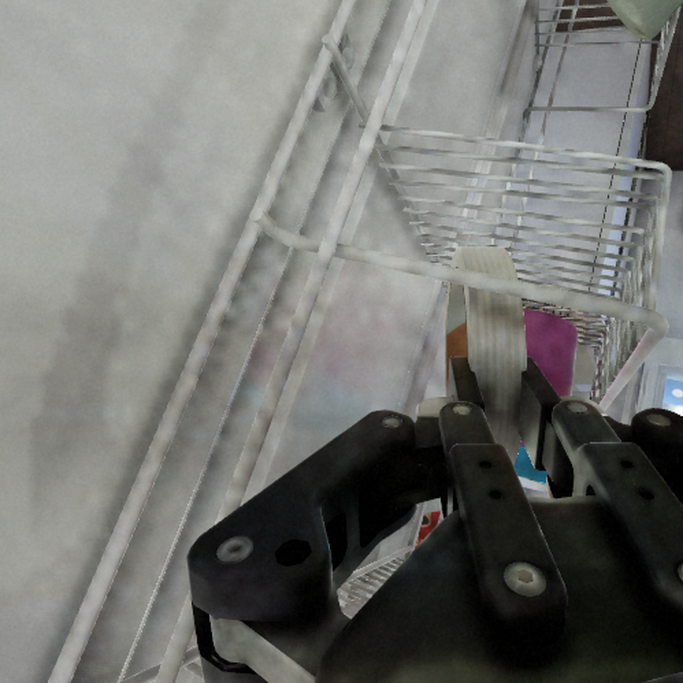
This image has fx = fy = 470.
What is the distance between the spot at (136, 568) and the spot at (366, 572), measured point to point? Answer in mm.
190
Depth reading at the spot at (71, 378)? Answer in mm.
115
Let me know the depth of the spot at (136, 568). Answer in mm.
146
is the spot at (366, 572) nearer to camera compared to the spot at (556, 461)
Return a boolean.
false
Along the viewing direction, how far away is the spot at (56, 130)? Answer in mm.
98
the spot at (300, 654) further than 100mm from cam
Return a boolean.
false
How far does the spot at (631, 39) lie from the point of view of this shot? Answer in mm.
1066
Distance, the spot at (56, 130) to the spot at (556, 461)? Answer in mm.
135
